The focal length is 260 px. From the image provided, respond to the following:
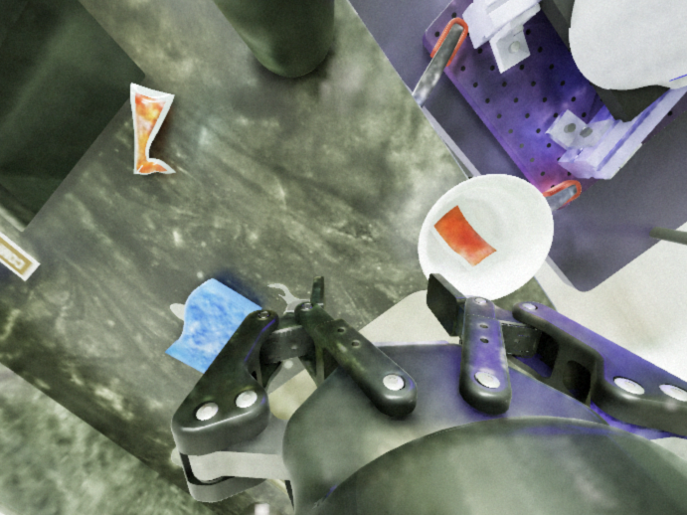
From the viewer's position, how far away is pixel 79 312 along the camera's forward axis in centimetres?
30.9

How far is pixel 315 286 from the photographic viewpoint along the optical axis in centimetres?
14.4

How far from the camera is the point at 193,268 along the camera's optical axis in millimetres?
296

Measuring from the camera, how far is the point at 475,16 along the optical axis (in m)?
0.303

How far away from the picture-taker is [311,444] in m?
0.060

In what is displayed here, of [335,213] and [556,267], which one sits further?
[556,267]

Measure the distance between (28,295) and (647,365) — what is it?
0.526 m

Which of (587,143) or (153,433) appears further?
(153,433)

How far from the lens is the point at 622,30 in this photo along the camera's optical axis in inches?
9.87

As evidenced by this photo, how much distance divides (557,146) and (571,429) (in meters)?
0.449

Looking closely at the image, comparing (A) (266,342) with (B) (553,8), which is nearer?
(A) (266,342)

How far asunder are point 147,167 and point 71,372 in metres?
0.312

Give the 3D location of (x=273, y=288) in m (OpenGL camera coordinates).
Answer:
(-0.085, -0.037, -0.306)

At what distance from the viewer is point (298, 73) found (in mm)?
233

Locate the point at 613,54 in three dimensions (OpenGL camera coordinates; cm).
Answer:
(25.8, 19.6, -26.7)

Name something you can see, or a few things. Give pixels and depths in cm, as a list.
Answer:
- packet [479, 245]: 28.4 cm
- orange boot-shaped cutout [145, 130]: 24.3 cm

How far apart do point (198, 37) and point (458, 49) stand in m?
0.282

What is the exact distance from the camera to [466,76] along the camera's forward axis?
339 millimetres
